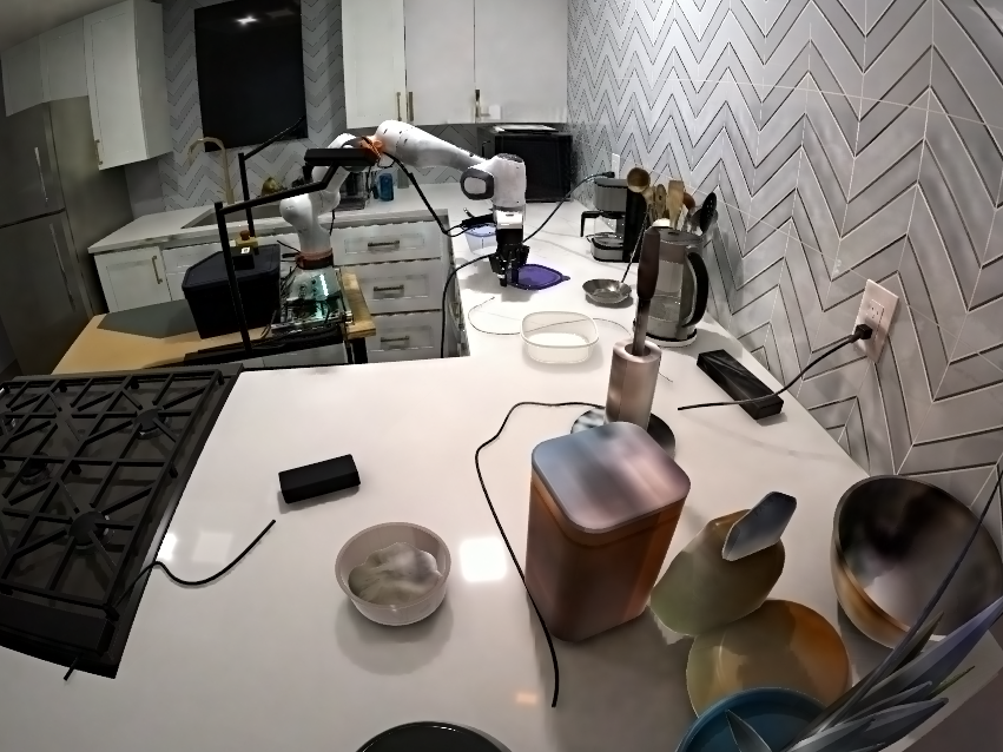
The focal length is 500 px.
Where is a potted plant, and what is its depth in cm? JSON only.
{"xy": [773, 718], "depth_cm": 25.8}
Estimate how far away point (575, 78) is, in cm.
218.1
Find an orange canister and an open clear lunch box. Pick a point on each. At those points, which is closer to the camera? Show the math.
Orange canister: pixel (580, 586), depth ≈ 43.1 cm
Open clear lunch box: pixel (567, 334), depth ≈ 114.9 cm
Comparison: 43.1 < 114.9
Closer: orange canister
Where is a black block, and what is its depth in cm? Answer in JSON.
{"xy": [343, 477], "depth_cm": 70.2}
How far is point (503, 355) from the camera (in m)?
1.069
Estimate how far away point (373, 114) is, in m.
2.290
